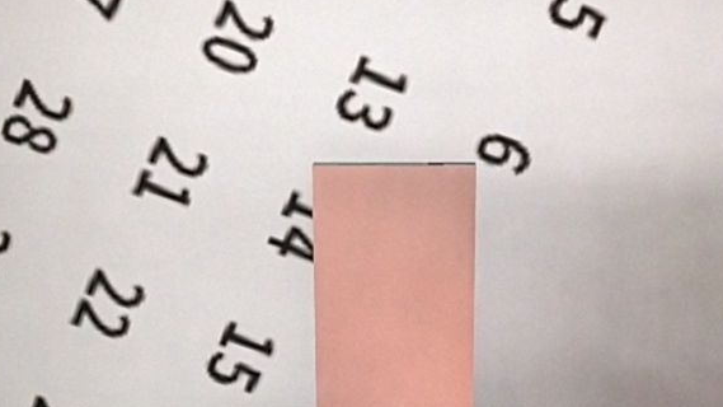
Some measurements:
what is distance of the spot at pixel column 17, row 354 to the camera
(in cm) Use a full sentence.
The camera sees the spot at pixel column 17, row 354 at a depth of 21.8 cm.

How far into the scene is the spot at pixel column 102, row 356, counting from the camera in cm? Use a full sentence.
In camera coordinates, the spot at pixel column 102, row 356 has a depth of 21.7 cm.

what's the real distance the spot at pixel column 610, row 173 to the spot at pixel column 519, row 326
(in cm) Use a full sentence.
The vector from the spot at pixel column 610, row 173 to the spot at pixel column 519, row 326 has a length of 3.0 cm.

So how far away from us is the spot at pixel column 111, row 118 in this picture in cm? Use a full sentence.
The estimated depth of the spot at pixel column 111, row 118 from the camera is 20.8 cm.

